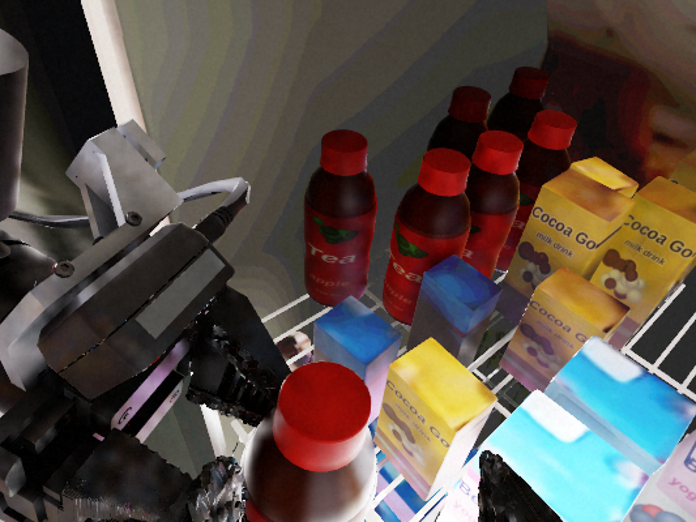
The spot at pixel (x=490, y=48) is less than 23 cm from camera, true? Return a boolean.
Answer:
False
Give me the depth of the yellow carton at (x=445, y=416).
Answer:
21.7 cm
Does the spot at pixel (x=596, y=85) appear deeper in the image than the spot at pixel (x=204, y=256)? Return a boolean.
Answer:
True
Which is farther away in this picture, the spot at pixel (x=124, y=449) or the spot at pixel (x=248, y=28)?
Answer:
The spot at pixel (x=248, y=28)
Which object, the spot at pixel (x=9, y=428) or the spot at pixel (x=120, y=364), has more distance to the camera?
Answer:
The spot at pixel (x=9, y=428)
